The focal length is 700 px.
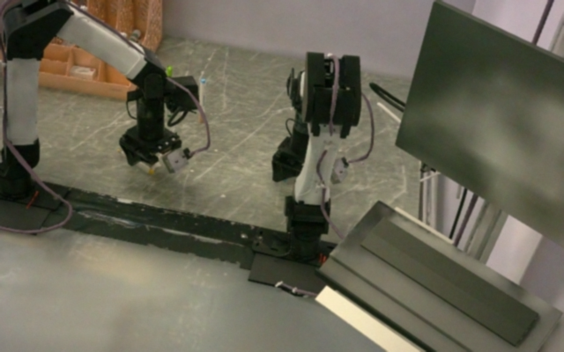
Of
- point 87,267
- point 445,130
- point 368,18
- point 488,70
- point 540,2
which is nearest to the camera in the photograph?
point 488,70

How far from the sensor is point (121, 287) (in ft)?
4.332

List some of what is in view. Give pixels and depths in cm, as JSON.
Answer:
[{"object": "small white box", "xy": [83, 71], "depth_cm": 178.1}, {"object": "keyboard", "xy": [405, 293], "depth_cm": 94.4}]

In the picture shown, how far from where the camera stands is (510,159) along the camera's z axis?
0.788 m

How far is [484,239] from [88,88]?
3.724 ft

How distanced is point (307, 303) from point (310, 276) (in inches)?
2.42

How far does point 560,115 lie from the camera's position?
72.5 centimetres

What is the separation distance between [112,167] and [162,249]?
0.277 m

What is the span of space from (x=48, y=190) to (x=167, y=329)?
0.360 metres

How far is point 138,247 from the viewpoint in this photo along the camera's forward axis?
139.8 cm

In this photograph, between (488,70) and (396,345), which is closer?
(488,70)

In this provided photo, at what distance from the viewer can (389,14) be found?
1894 millimetres

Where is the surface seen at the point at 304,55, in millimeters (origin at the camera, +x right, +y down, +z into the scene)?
(64, -346, 2011)

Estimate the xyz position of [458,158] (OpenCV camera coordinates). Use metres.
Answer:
(0.210, -0.020, 0.837)

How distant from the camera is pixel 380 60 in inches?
78.15

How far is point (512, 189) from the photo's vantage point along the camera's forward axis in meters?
0.803

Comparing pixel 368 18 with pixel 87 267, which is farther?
pixel 368 18

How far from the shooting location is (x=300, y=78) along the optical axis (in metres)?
1.387
